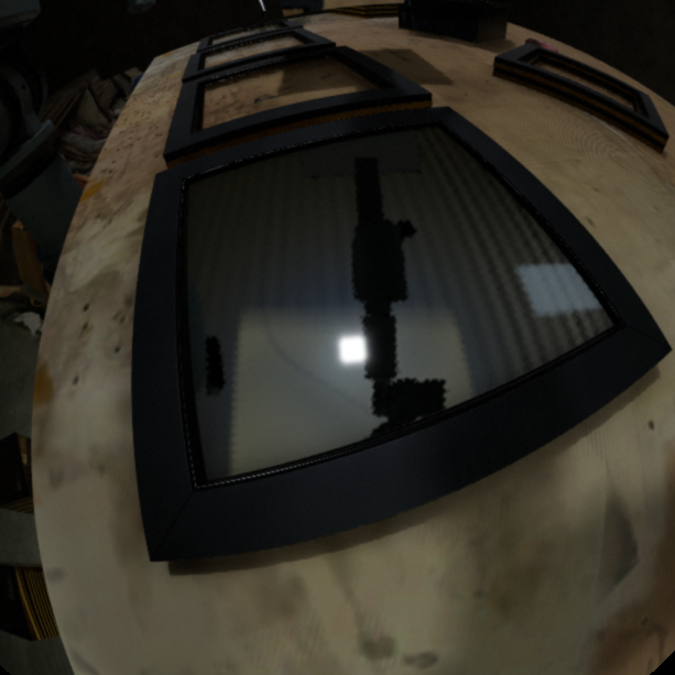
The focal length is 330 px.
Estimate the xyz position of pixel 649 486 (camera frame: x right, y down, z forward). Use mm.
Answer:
(120, 61, 80)

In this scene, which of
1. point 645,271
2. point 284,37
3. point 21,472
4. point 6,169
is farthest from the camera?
point 21,472

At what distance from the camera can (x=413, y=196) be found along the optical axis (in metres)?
0.143

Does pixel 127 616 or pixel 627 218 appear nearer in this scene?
pixel 127 616

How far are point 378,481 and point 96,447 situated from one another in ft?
0.361

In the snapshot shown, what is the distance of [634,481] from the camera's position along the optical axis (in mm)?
82

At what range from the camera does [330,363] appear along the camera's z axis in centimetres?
10.7

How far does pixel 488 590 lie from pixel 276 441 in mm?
83

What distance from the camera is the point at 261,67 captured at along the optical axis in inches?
11.21

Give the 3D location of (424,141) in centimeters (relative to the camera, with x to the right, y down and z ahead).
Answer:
(5.2, -11.5, 16.8)

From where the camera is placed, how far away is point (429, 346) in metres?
0.107

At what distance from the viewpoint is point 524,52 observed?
26.5cm

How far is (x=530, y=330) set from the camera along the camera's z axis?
0.106 m

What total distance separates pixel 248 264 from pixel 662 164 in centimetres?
38.1

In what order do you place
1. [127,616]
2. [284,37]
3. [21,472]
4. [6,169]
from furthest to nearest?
[21,472] > [284,37] > [6,169] > [127,616]

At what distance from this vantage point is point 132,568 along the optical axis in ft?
0.273

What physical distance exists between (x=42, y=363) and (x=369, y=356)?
0.544 feet

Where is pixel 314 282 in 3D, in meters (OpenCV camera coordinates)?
(-0.009, -0.021, 0.123)

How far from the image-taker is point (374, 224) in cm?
13.6

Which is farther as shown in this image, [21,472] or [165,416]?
[21,472]

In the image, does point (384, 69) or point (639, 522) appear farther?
point (384, 69)

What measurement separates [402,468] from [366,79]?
0.314 m

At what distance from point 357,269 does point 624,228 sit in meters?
0.171
